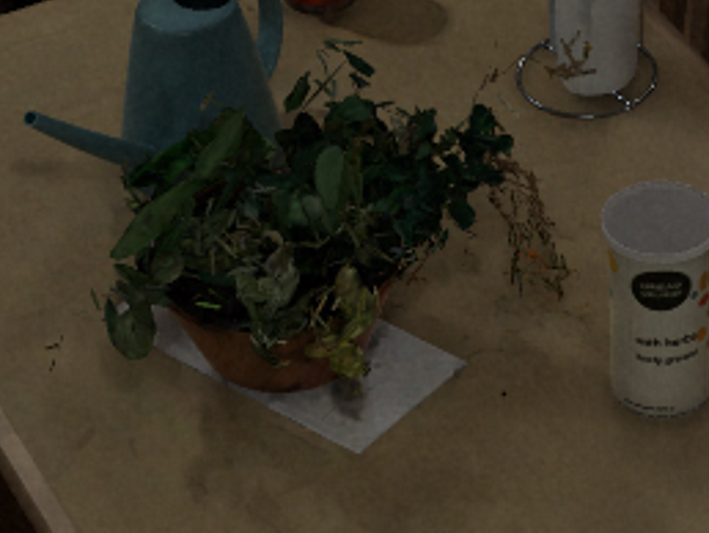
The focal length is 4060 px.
Give me the range from the camera to the white can at (x=644, y=306). I need it in meters. Round it. Number only.
3.2

Where along the depth axis is the green plant at (x=204, y=210), counting from the camera? I need it in meters. Round it. Number only.
3.3

What's the camera's distance to the point at (x=111, y=212)? I need it in meters. Round it. Number only.
3.5

